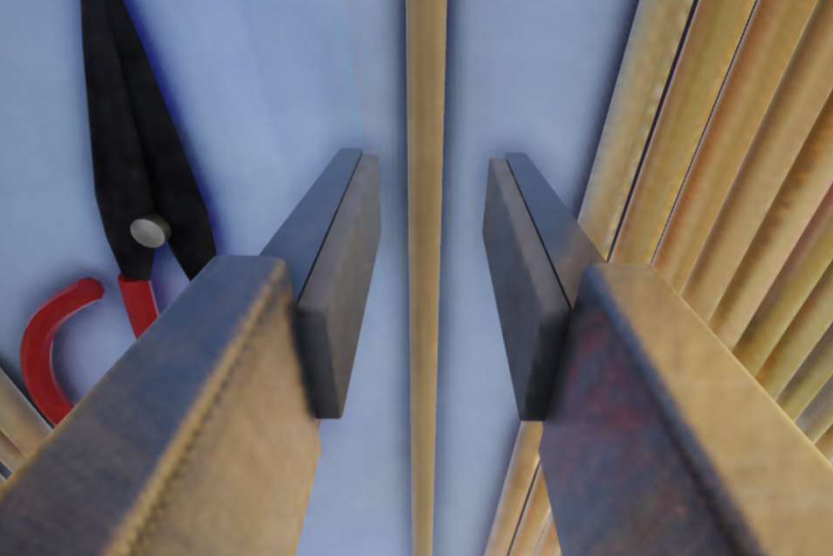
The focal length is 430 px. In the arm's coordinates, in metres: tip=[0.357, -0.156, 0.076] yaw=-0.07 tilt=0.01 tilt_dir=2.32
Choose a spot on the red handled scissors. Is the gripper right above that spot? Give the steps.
Red handled scissors: pixel (119, 68)
Where the gripper would land: (433, 174)
Offset right in the picture ~ -0.066 m
Offset up in the picture ~ 0.020 m
Picture right, in the arm's axes = (cos(yaw), sin(yaw)) = (cos(-0.07), sin(-0.07)) = (0.998, -0.070)
Picture up, in the arm's axes = (-sin(yaw), cos(yaw)) = (0.070, 0.998)
Move = offset right * picture right + offset up * picture up = -0.066 * (0.998, -0.070) + 0.020 * (0.070, 0.998) = (-0.064, 0.025) m
Goal = tip + move = (0.357, -0.156) + (-0.064, 0.025) = (0.293, -0.131) m
Distance to move = sqrt((-0.064)**2 + 0.025**2) = 0.069 m
Lined up (within 0.02 m)? 0.069 >= 0.02, so no
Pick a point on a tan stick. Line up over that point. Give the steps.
Tan stick: pixel (647, 81)
Where the gripper would land: (433, 174)
Offset right in the picture ~ 0.043 m
Offset up in the picture ~ 0.022 m
Picture right, in the arm's axes = (cos(yaw), sin(yaw)) = (cos(-0.07), sin(-0.07)) = (0.998, -0.070)
Picture up, in the arm's axes = (-sin(yaw), cos(yaw)) = (0.070, 0.998)
Move = offset right * picture right + offset up * picture up = 0.043 * (0.998, -0.070) + 0.022 * (0.070, 0.998) = (0.044, 0.019) m
Goal = tip + move = (0.357, -0.156) + (0.044, 0.019) = (0.401, -0.137) m
Distance to move = sqrt(0.044**2 + 0.019**2) = 0.048 m
Lined up already (within 0.02 m)? 0.048 >= 0.02, so no
